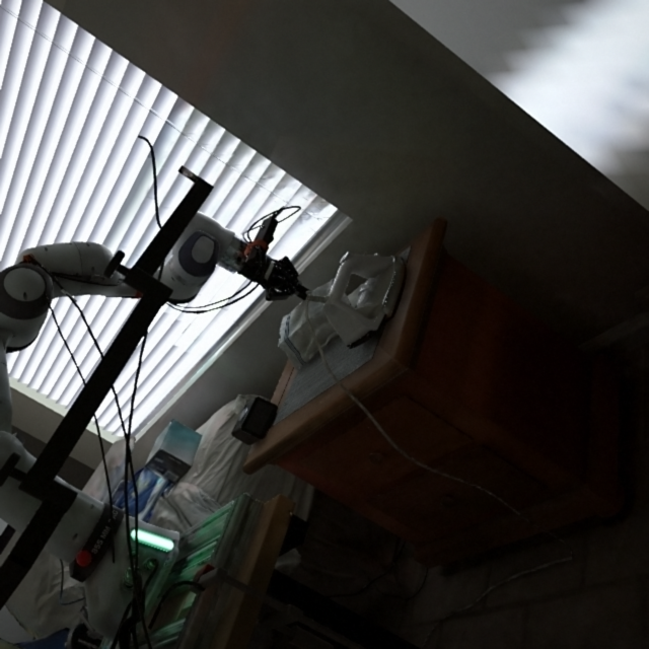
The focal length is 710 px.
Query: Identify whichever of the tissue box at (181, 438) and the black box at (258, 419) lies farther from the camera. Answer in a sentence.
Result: I think the tissue box.
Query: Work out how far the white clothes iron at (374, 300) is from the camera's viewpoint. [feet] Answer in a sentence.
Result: The camera is 4.7 ft from the white clothes iron at (374, 300).
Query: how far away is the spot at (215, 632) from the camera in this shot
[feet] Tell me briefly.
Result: Roughly 3.3 ft.
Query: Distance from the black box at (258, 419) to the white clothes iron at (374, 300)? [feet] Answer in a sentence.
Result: It's about 1.6 ft.
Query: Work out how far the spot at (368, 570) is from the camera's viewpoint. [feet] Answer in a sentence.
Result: It's 6.7 ft away.
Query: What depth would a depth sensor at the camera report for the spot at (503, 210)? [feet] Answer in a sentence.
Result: It's about 5.2 ft away.
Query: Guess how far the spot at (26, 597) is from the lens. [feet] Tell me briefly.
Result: Close to 7.0 ft.
